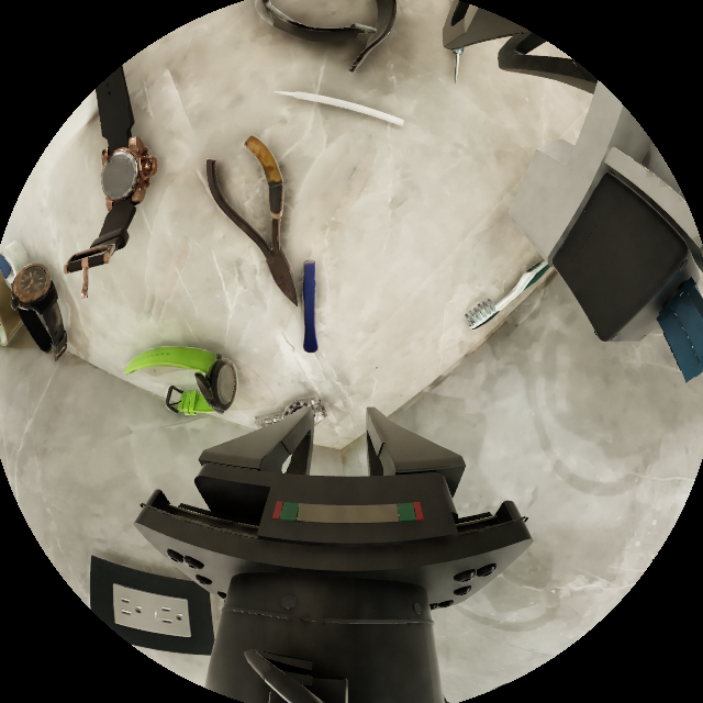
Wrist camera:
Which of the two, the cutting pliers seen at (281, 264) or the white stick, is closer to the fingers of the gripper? The cutting pliers.
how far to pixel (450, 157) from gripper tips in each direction Right: 7.2 cm, then up: 15.9 cm, then forward: 4.1 cm.
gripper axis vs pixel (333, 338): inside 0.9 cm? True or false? False.
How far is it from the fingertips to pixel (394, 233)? 12.5 cm.
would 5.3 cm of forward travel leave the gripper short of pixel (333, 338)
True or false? True.
